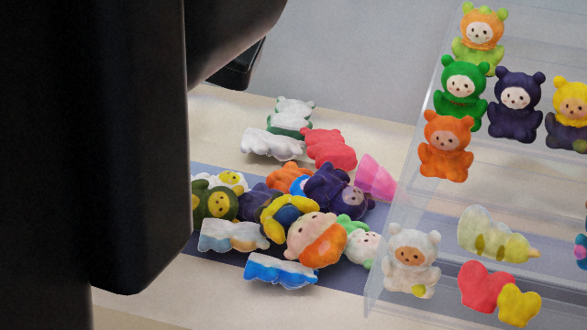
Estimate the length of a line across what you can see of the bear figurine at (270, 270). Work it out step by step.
True span ≈ 5.3 cm
Edge pixels: (245, 265), (317, 280)
Apparent span = √((317 - 245)² + (280 - 265)²) = 74 px
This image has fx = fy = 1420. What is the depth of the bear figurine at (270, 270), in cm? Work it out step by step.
Distance from the camera = focal length · true span / apparent span = 1420 · 5.3 / 74 = 101.7 cm
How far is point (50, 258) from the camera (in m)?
0.506
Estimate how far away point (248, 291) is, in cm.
105.4
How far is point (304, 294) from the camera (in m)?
1.052
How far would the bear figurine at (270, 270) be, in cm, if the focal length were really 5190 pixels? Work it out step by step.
Distance from the camera = focal length · true span / apparent span = 5190 · 5.3 / 74 = 371.7 cm
